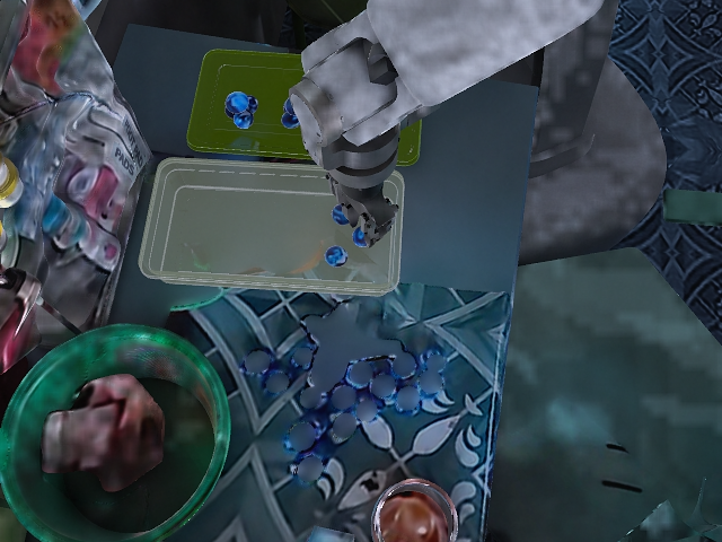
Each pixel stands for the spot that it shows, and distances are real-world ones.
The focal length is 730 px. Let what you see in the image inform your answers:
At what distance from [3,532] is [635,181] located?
1.33m

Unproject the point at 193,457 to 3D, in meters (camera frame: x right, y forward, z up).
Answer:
(-0.190, 0.830, -0.212)

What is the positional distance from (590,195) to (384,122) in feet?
3.38

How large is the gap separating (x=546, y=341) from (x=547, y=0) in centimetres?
96.0

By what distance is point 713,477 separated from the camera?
4.102ft

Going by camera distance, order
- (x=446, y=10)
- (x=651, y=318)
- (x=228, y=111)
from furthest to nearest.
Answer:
(x=651, y=318), (x=228, y=111), (x=446, y=10)

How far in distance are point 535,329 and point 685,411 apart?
0.29 metres

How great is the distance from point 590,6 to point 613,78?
128.5cm

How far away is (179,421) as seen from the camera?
2.777ft

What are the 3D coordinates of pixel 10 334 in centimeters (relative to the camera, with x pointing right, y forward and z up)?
(-33.7, 70.4, -6.1)

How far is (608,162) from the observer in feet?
5.14

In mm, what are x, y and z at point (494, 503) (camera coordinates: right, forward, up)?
(227, 1239, -393)

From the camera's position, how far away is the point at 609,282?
54.71 inches

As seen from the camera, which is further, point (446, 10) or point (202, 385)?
point (202, 385)

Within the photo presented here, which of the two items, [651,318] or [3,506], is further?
[651,318]

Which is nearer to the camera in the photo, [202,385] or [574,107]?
[202,385]

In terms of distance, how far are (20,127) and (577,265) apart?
1.03 m

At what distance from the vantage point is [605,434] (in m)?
1.28

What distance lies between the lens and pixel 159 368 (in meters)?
0.84

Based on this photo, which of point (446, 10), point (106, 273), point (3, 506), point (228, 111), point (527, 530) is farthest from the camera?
point (527, 530)

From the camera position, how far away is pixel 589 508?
123.3cm

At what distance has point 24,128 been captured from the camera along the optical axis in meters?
0.70

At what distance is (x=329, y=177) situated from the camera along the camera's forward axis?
82.2cm
